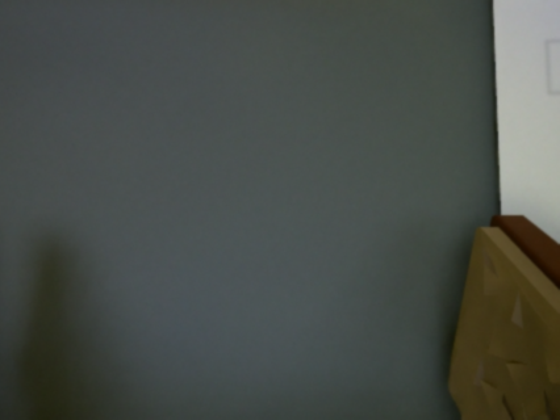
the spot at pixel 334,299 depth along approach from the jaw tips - 1.2 cm
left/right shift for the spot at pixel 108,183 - left: 1.7 cm
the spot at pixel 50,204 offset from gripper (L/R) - left: 2.6 cm
